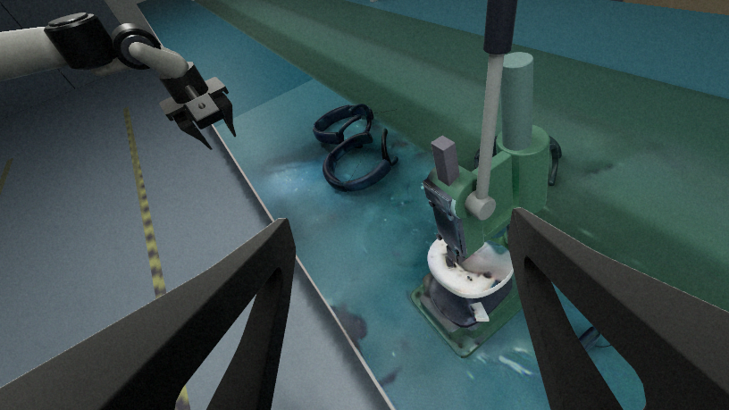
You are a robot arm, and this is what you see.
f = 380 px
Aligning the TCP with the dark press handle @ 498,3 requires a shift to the right.
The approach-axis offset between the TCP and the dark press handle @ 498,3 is 20.5 centimetres.
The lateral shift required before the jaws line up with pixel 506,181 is 13.6 centimetres right.
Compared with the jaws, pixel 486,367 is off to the right.
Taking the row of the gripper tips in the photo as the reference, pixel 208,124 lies above it.
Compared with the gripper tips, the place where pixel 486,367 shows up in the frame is lower.
